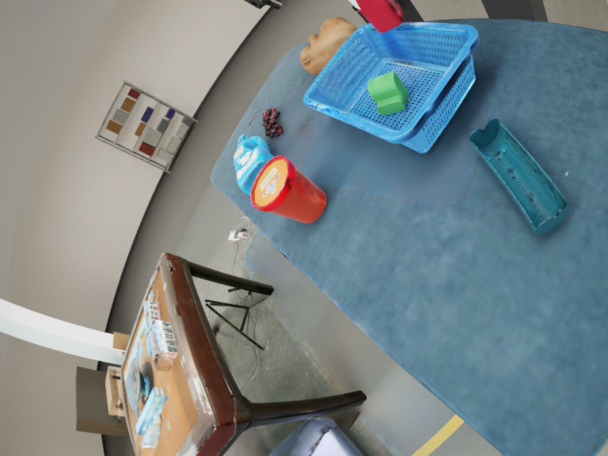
- Which is closer to the camera if you compare the red canister at (305,195) and the dark teal trough holder at (545,196)?
- the dark teal trough holder
- Compute the norm of the vector from point (172,445) to the green compartment box at (389,99).
- about 1217 mm
- What's the depth to the blue basket at (313,97)?
- about 607 mm
- Point (497,238) to the red canister at (305,195), how far?
- about 348 mm
- Give the depth of the green compartment box at (389,99) relative to the camera.
- about 508 mm
